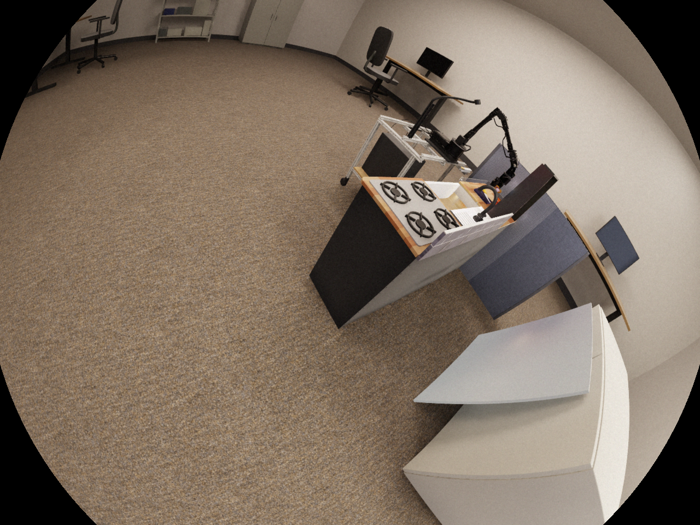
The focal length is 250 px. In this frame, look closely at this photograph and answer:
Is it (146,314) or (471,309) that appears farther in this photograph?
(471,309)

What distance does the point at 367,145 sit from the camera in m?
1.316

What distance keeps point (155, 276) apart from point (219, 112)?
1438 millimetres

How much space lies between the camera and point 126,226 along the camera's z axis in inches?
30.64

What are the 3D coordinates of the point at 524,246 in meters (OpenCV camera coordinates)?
(1.042, -0.093, 1.246)

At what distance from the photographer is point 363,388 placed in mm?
882

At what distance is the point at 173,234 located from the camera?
0.877 meters

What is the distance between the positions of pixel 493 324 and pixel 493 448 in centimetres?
108.8

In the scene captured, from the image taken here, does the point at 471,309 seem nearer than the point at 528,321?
Yes

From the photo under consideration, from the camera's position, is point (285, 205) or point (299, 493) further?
point (285, 205)

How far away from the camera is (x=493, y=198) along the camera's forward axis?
3.972 ft

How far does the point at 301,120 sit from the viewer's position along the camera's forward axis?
1.893 meters

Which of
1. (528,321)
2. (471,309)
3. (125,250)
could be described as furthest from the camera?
(528,321)

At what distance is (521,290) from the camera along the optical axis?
1.304 metres

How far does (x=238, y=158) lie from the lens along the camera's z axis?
1298 mm

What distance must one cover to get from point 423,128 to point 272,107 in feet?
4.391

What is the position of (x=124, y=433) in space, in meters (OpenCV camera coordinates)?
(-0.699, 0.530, 0.418)

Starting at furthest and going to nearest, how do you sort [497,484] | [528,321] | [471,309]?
[528,321]
[471,309]
[497,484]

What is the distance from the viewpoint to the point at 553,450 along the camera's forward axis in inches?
12.77

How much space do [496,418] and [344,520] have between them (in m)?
0.645

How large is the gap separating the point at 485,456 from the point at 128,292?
4.248ft

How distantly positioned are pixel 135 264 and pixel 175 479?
2.561 feet

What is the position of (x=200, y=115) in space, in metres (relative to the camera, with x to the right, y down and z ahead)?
(-1.102, -1.090, 1.406)
